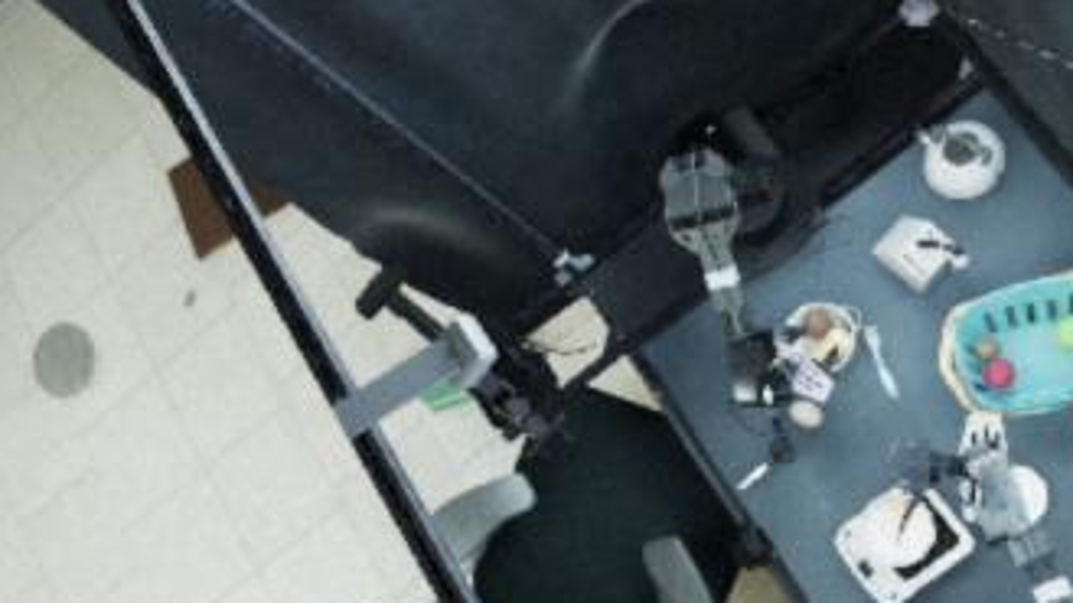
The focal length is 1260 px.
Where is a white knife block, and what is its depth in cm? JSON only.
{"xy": [914, 262], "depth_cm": 197.4}
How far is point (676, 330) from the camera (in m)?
2.23
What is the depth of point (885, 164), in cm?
213.4
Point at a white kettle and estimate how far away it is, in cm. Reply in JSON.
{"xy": [989, 174], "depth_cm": 202.5}
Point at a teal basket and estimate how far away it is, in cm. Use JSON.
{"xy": [1071, 369], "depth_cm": 197.7}
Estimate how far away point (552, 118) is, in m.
1.89
